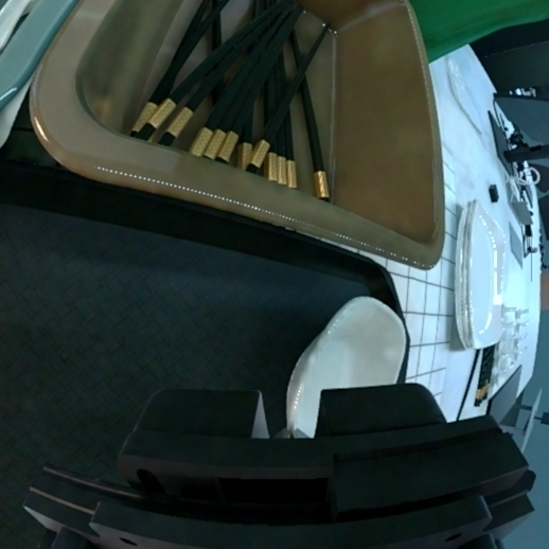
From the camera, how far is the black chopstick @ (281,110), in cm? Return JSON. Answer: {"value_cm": 19.4}
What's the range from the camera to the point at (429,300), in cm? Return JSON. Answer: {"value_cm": 34.8}
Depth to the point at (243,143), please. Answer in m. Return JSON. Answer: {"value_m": 0.183}
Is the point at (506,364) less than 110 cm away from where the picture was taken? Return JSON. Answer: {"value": true}
